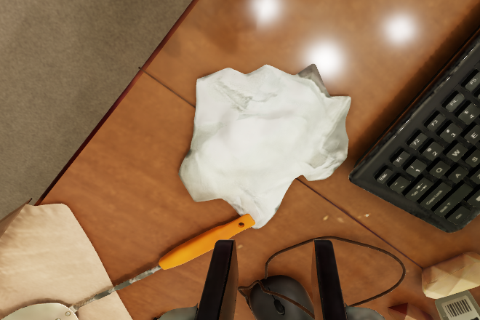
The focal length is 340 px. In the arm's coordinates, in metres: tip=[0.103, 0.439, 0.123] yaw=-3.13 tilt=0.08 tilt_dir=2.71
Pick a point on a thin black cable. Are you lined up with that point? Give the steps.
Thin black cable: pixel (366, 245)
Spot straight below the gripper: (265, 104)
Error right in the picture ≈ 0.093 m
Error up in the picture ≈ -0.147 m
Picture right, in the arm's axes = (cos(yaw), sin(yaw)) = (cos(-3.13), sin(-3.13)) = (-1.000, -0.012)
Picture up, in the arm's axes = (-sin(yaw), cos(yaw)) = (0.012, -1.000)
Move = error right × picture right + error up × picture up = 0.093 × (-1.000, -0.012) + (-0.147) × (0.012, -1.000) = (-0.095, 0.146) m
New position = tip + move = (0.103, 0.439) + (-0.095, 0.146) = (0.008, 0.585) m
Distance to move = √((-0.095)² + 0.146²) = 0.174 m
Lined up (within 0.02 m)? 0.174 ≥ 0.02, so no
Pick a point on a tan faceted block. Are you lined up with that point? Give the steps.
Tan faceted block: pixel (479, 268)
Spot straight below the gripper: (265, 104)
Error right in the picture ≈ 0.210 m
Error up in the picture ≈ -0.175 m
Picture right, in the arm's axes = (cos(yaw), sin(yaw)) = (cos(-3.13), sin(-3.13)) = (-1.000, -0.012)
Picture up, in the arm's axes = (-sin(yaw), cos(yaw)) = (0.012, -1.000)
Move = error right × picture right + error up × picture up = 0.210 × (-1.000, -0.012) + (-0.175) × (0.012, -1.000) = (-0.212, 0.172) m
New position = tip + move = (0.103, 0.439) + (-0.212, 0.172) = (-0.109, 0.611) m
Distance to move = √((-0.212)² + 0.172²) = 0.273 m
Lined up (within 0.02 m)? 0.273 ≥ 0.02, so no
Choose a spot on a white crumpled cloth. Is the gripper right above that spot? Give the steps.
White crumpled cloth: pixel (249, 121)
Spot straight below the gripper: (265, 104)
Error right in the picture ≈ -0.013 m
Error up in the picture ≈ -0.012 m
Picture right, in the arm's axes = (cos(yaw), sin(yaw)) = (cos(-3.13), sin(-3.13)) = (-1.000, -0.012)
Picture up, in the arm's axes = (-sin(yaw), cos(yaw)) = (0.012, -1.000)
Move = error right × picture right + error up × picture up = -0.013 × (-1.000, -0.012) + (-0.012) × (0.012, -1.000) = (0.013, 0.012) m
New position = tip + move = (0.103, 0.439) + (0.013, 0.012) = (0.116, 0.451) m
Distance to move = √(0.013² + 0.012²) = 0.018 m
Lined up (within 0.02 m)? 0.018 < 0.02, so yes
